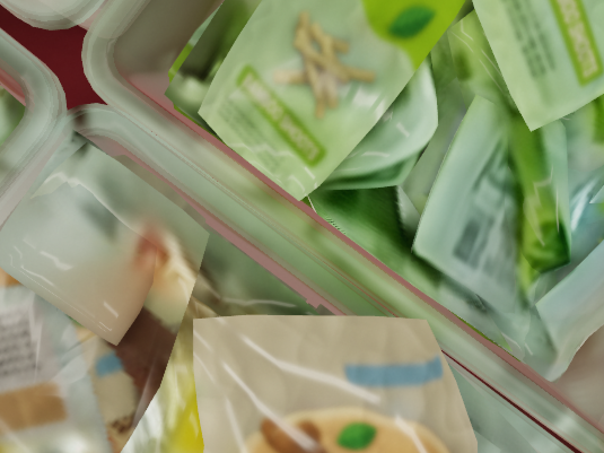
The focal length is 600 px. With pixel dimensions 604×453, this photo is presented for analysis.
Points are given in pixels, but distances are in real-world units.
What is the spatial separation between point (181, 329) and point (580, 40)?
20.6 centimetres

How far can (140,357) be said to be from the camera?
20.4 centimetres

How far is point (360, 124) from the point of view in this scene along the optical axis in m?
0.240

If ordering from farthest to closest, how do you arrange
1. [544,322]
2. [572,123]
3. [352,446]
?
[544,322], [572,123], [352,446]

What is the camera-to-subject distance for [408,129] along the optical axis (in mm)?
244

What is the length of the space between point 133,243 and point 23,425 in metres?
0.072

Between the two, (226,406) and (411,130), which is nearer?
(226,406)

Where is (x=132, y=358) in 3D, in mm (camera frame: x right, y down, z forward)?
(-59, 46, 204)

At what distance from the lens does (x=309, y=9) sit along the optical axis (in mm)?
258

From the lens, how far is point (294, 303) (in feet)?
0.762

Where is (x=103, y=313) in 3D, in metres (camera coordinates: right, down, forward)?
(-0.065, 0.029, 0.194)

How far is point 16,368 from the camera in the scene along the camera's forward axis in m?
0.199

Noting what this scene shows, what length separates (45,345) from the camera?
0.657 feet

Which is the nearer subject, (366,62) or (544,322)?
(366,62)

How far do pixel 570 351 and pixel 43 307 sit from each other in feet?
0.852

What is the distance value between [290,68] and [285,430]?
147mm

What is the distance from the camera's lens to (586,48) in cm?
26.3

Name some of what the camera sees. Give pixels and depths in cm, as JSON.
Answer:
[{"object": "walnut biscuit pack", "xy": [296, 449], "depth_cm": 19.2}]
